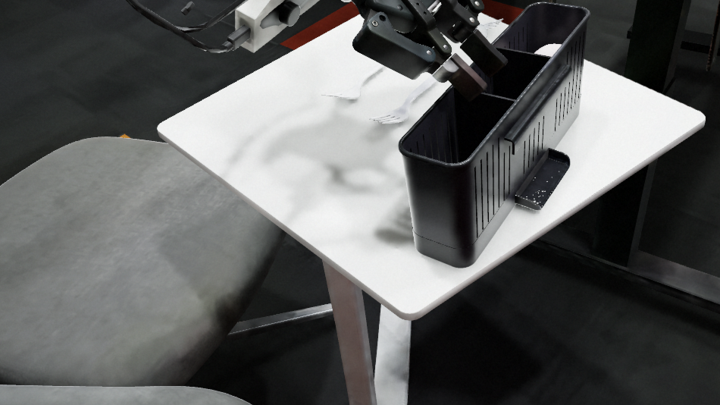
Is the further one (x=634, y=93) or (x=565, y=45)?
(x=634, y=93)

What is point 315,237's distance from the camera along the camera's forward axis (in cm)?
61.2

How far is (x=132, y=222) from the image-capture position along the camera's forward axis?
1056 millimetres

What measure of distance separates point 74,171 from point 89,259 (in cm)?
22.7

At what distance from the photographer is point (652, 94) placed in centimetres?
70.9

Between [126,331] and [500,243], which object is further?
[126,331]

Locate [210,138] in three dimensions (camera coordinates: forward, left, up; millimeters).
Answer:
(746, 165, 71)

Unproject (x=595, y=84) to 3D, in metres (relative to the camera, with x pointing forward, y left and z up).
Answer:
(0.734, -0.256, 0.128)

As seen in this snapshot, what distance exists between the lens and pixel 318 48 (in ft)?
2.833

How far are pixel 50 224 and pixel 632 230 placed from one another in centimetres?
99.2

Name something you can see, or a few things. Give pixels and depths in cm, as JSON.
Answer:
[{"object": "fork", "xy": [398, 114], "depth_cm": 73.0}]

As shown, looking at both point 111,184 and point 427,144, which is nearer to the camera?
point 427,144

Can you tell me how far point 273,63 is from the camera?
85.0cm

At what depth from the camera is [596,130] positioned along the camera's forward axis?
676 millimetres

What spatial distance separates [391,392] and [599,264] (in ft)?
1.554

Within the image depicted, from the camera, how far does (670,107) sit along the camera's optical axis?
68.9 centimetres

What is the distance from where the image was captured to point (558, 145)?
0.667 m

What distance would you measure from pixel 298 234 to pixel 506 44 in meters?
0.262
